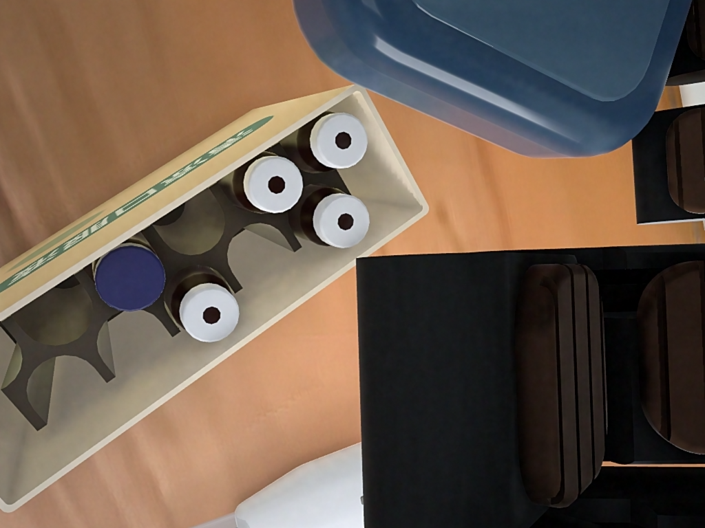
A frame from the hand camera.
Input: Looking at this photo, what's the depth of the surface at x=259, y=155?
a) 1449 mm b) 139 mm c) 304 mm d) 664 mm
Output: b
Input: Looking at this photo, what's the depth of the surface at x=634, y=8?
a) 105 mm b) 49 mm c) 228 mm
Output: a
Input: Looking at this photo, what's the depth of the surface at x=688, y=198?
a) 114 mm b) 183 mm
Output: a
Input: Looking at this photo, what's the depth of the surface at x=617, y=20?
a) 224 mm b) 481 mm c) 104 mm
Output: c
